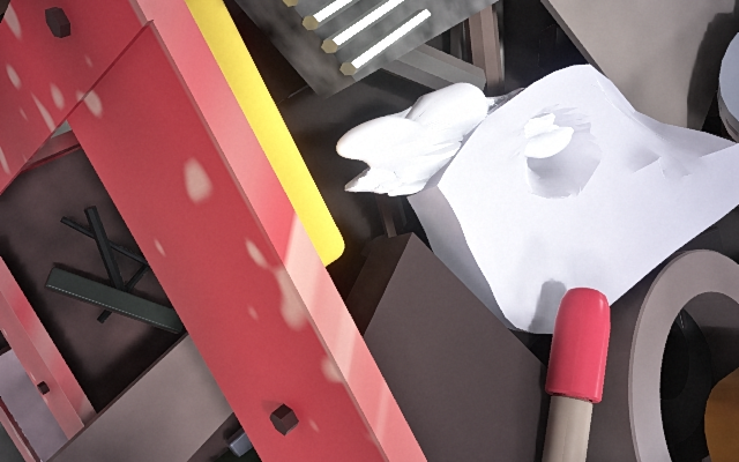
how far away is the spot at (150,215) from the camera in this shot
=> 18.4 centimetres
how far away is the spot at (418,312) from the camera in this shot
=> 17.9 centimetres
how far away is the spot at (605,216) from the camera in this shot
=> 22.6 centimetres
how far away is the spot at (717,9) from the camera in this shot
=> 28.9 centimetres
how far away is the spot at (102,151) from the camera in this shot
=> 18.7 centimetres
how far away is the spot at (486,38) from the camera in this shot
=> 25.5 centimetres
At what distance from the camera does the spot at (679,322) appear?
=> 27.6 centimetres
